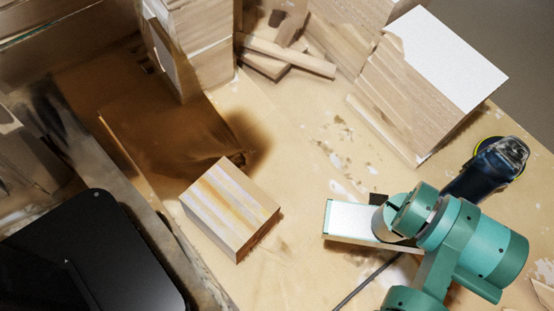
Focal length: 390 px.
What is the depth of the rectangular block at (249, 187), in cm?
62.9
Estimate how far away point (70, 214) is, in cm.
105.9
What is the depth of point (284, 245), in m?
0.666
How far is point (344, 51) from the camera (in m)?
0.841
